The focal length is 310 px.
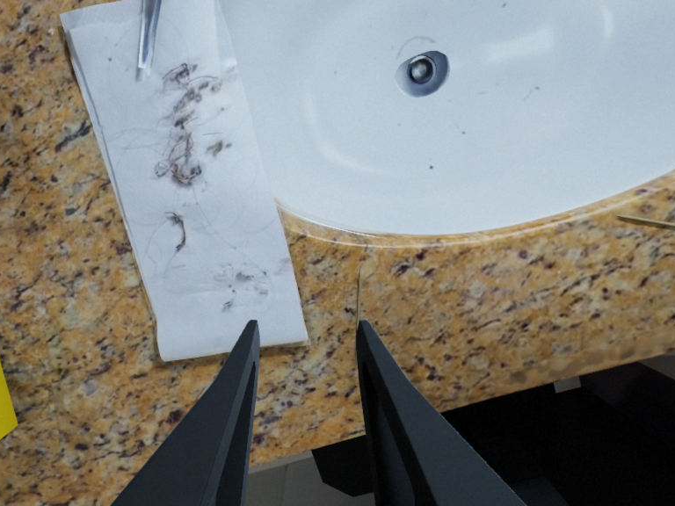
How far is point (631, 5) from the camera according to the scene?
0.30m

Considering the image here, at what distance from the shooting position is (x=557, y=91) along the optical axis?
1.051ft

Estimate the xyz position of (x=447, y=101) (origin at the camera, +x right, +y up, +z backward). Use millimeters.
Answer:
(111, 159, -340)

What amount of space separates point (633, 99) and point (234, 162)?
32.6 centimetres

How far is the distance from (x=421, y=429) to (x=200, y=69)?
0.20 m

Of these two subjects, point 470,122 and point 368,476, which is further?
point 368,476

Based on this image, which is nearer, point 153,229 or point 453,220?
point 153,229

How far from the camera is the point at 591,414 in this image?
38.26 inches

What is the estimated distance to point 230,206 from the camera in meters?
0.18

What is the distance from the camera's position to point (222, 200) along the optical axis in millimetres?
179

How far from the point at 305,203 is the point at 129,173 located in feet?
0.40

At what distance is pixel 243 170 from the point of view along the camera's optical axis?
0.18 m

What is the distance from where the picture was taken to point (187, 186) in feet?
0.59

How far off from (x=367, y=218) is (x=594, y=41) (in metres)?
0.27

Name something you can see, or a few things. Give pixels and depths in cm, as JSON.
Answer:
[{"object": "metal tweezers", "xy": [146, 32], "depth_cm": 15.9}]

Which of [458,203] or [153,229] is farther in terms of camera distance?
[458,203]

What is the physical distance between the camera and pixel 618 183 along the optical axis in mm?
237

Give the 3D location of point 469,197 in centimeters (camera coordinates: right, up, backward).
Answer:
(11.0, 4.8, -28.3)
